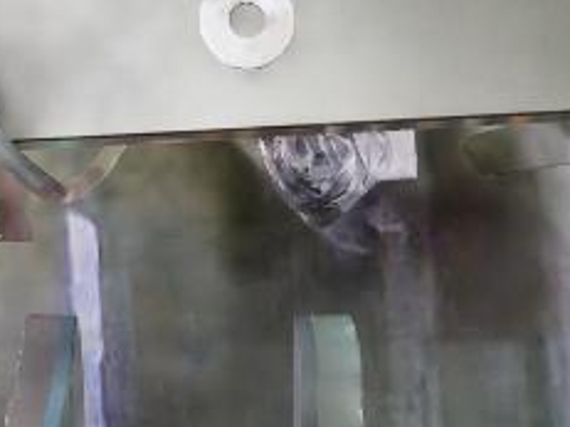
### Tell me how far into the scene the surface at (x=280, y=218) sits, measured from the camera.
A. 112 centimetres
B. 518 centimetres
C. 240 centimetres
A

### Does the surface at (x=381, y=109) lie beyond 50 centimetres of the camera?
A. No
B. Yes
A

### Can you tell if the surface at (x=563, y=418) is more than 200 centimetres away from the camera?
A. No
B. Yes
A

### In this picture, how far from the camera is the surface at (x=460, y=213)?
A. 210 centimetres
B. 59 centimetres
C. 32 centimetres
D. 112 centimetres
D

